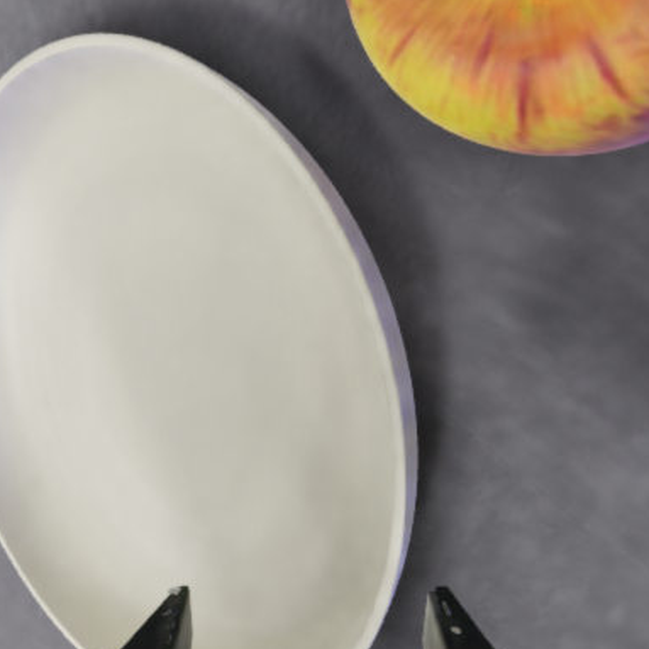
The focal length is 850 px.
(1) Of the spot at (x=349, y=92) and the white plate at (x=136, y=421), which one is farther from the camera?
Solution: the white plate at (x=136, y=421)
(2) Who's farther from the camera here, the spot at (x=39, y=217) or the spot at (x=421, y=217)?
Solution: the spot at (x=39, y=217)
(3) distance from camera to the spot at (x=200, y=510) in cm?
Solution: 26.6 cm
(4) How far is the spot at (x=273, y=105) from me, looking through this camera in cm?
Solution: 22.2 cm
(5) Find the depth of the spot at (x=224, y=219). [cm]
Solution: 23.6 cm
